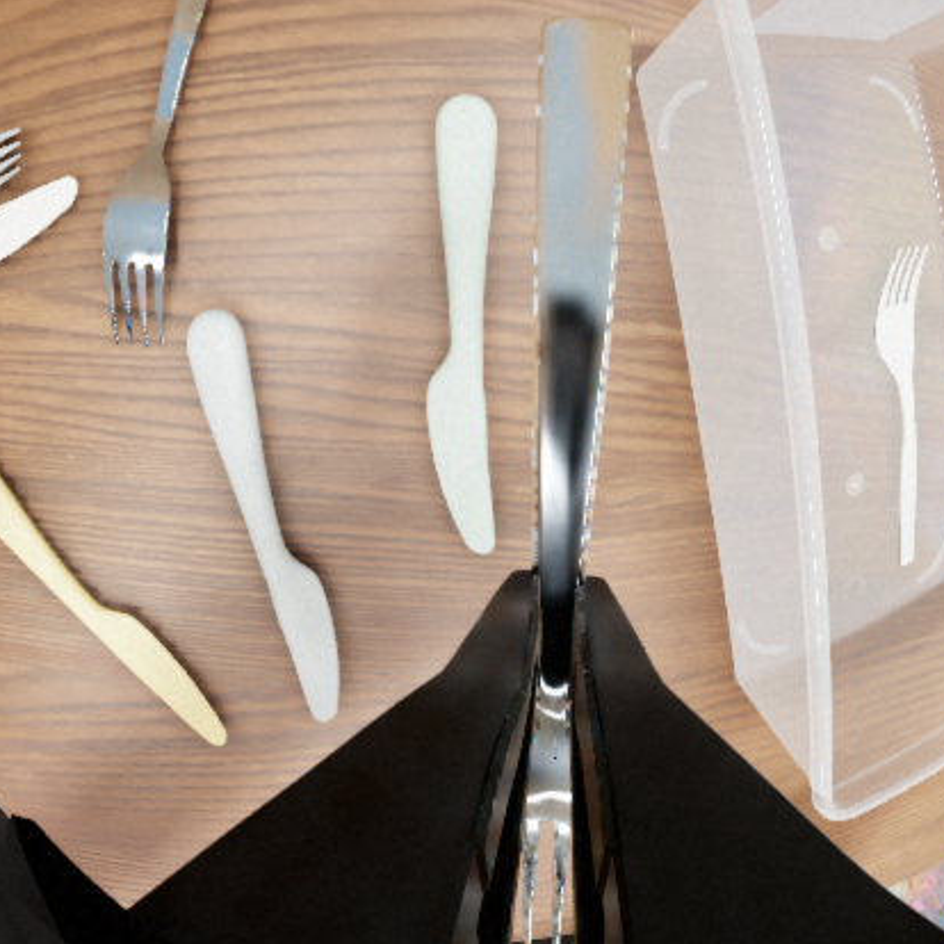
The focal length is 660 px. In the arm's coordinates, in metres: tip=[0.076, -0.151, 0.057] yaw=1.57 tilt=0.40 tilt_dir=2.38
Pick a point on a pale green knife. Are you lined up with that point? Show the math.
Pale green knife: pixel (461, 484)
Spot straight below the gripper: (456, 420)
Error right in the picture ≈ 0.002 m
Error up in the picture ≈ -0.024 m
Picture right, in the arm's axes = (cos(yaw), sin(yaw)) = (cos(1.57), sin(1.57)) = (0.001, 1.000)
Picture up, in the arm's axes = (-sin(yaw), cos(yaw)) = (-1.000, 0.001)
Move = error right * picture right + error up * picture up = 0.002 * (0.001, 1.000) + (-0.024) * (-1.000, 0.001) = (0.024, 0.002) m
Goal = tip + move = (0.076, -0.151) + (0.024, 0.002) = (0.100, -0.149) m
Length of the move = sqrt(0.024^2 + 0.002^2) = 0.024 m
Lined up (within 0.02 m)? 0.024 >= 0.02, so no
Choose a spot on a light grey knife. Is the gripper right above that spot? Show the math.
Light grey knife: pixel (208, 329)
Spot straight below the gripper: (456, 420)
Error right in the picture ≈ -0.090 m
Error up in the picture ≈ 0.034 m
Picture right, in the arm's axes = (cos(yaw), sin(yaw)) = (cos(1.57), sin(1.57)) = (0.001, 1.000)
Picture up, in the arm's axes = (-sin(yaw), cos(yaw)) = (-1.000, 0.001)
Move = error right * picture right + error up * picture up = -0.090 * (0.001, 1.000) + 0.034 * (-1.000, 0.001) = (-0.034, -0.090) m
Goal = tip + move = (0.076, -0.151) + (-0.034, -0.090) = (0.042, -0.241) m
Length of the move = sqrt((-0.034)^2 + (-0.090)^2) = 0.096 m
Lined up (within 0.02 m)? 0.096 >= 0.02, so no
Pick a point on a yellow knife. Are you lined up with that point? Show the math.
Yellow knife: pixel (165, 676)
Spot straight below the gripper: (456, 420)
Error right in the picture ≈ -0.126 m
Error up in the picture ≈ -0.107 m
Picture right, in the arm's axes = (cos(yaw), sin(yaw)) = (cos(1.57), sin(1.57)) = (0.001, 1.000)
Picture up, in the arm's axes = (-sin(yaw), cos(yaw)) = (-1.000, 0.001)
Move = error right * picture right + error up * picture up = -0.126 * (0.001, 1.000) + (-0.107) * (-1.000, 0.001) = (0.107, -0.126) m
Goal = tip + move = (0.076, -0.151) + (0.107, -0.126) = (0.183, -0.277) m
Length of the move = sqrt(0.107^2 + (-0.126)^2) = 0.165 m
Lined up (within 0.02 m)? 0.165 >= 0.02, so no
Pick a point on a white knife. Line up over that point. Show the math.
White knife: pixel (19, 224)
Spot straight below the gripper: (456, 420)
Error right in the picture ≈ -0.173 m
Error up in the picture ≈ 0.075 m
Picture right, in the arm's axes = (cos(yaw), sin(yaw)) = (cos(1.57), sin(1.57)) = (0.001, 1.000)
Picture up, in the arm's axes = (-sin(yaw), cos(yaw)) = (-1.000, 0.001)
Move = error right * picture right + error up * picture up = -0.173 * (0.001, 1.000) + 0.075 * (-1.000, 0.001) = (-0.075, -0.173) m
Goal = tip + move = (0.076, -0.151) + (-0.075, -0.173) = (0.001, -0.324) m
Length of the move = sqrt((-0.075)^2 + (-0.173)^2) = 0.189 m
Lined up before moving (within 0.02 m)? 0.189 >= 0.02, so no
